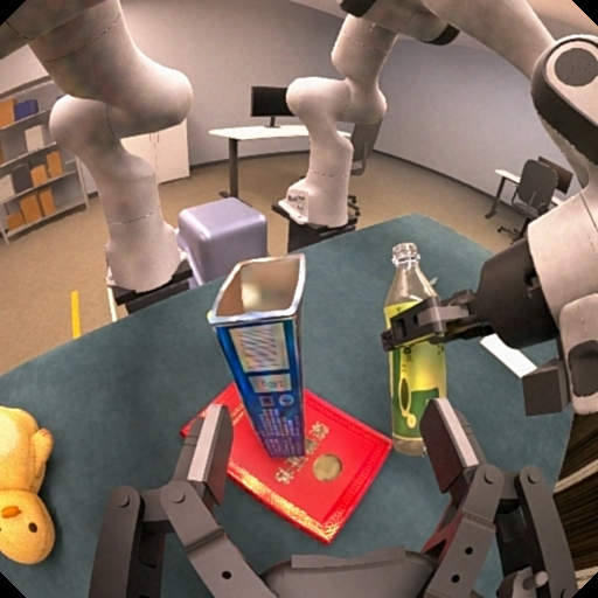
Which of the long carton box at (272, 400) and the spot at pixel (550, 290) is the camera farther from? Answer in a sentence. The long carton box at (272, 400), it's more distant.
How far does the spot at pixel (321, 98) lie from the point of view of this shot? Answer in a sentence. The camera is 0.512 meters from the spot at pixel (321, 98).
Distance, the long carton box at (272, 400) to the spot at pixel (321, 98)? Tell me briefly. About 0.616 meters, straight-line.
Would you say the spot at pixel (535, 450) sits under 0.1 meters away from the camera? No
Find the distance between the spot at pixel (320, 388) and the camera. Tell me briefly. Looks like 0.374 meters.
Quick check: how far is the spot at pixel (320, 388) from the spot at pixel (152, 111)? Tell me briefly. ~0.469 meters
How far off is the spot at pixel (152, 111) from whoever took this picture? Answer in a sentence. The spot at pixel (152, 111) sits about 0.300 meters away.
